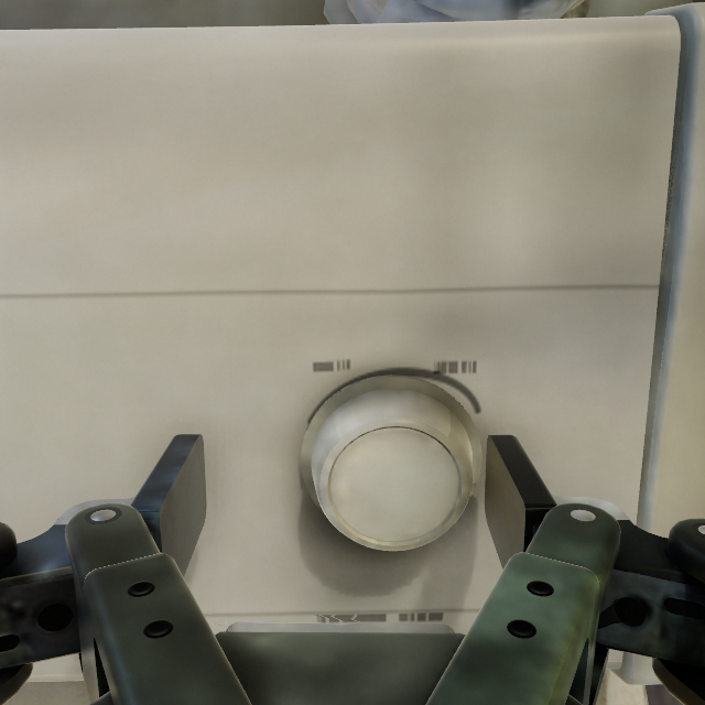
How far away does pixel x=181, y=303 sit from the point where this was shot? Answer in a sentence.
The distance between the camera and pixel x=181, y=303 comes out to 0.166 metres.
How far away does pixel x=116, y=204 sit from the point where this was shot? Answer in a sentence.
The distance between the camera and pixel x=116, y=204 comes out to 0.160 metres.
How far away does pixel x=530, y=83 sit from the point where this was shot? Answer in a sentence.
The distance between the camera and pixel x=530, y=83 comes out to 0.154 metres.
